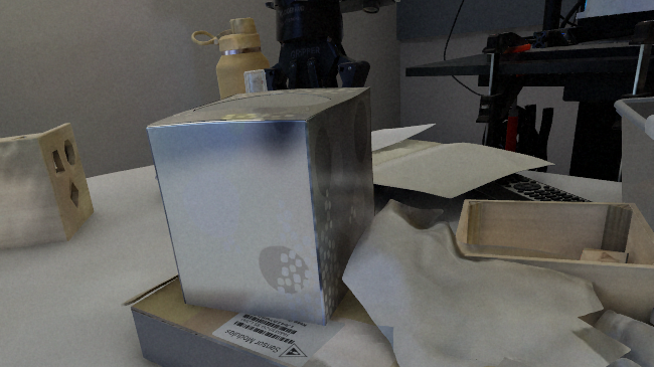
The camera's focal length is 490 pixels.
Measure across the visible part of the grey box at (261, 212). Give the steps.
True size ≈ 15.1 cm
Opposite edges: (257, 92), (266, 316)
Apparent size = √((266 − 257)² + (316 − 92)²) = 224 px
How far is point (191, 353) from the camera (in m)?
0.339
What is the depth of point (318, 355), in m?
0.283
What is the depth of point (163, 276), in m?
0.532
